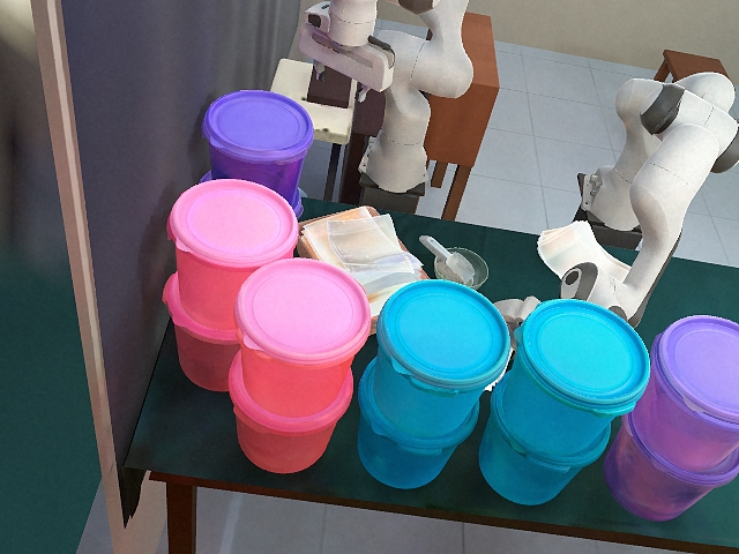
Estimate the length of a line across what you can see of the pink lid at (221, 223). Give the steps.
True size ≈ 20.7 cm
Opposite edges: (170, 223), (297, 223)
Size in pixels = 297 - 170 = 127 px
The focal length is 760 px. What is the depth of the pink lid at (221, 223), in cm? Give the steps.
Distance = focal length × true size / size in pixels = 760 × 20.7 / 127 = 123.9 cm
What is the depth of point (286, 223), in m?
1.30
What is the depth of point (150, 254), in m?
1.31
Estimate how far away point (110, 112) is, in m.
0.96
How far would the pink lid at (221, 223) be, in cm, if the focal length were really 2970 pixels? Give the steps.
Distance = focal length × true size / size in pixels = 2970 × 20.7 / 127 = 484.1 cm
